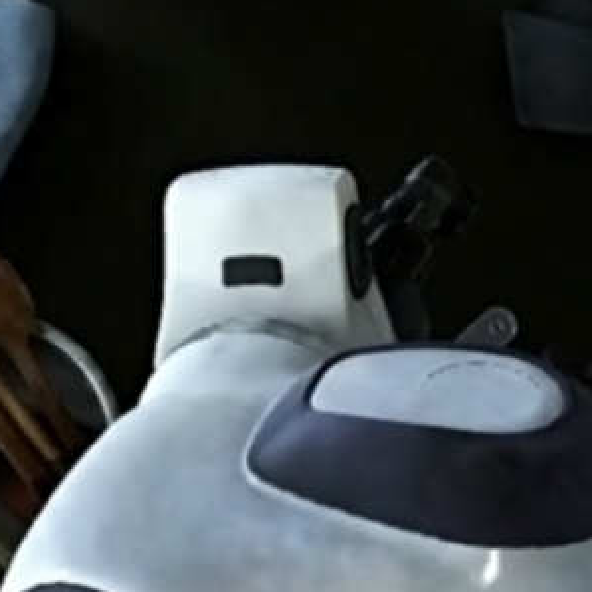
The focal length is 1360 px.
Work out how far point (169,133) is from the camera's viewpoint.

86.6 centimetres

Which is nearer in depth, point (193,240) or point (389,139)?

point (193,240)

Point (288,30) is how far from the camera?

89.0 centimetres

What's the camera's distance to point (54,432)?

79.9 centimetres

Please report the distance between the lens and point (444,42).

88.5 centimetres

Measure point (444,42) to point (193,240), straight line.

46.7 centimetres

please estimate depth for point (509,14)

85.1 centimetres

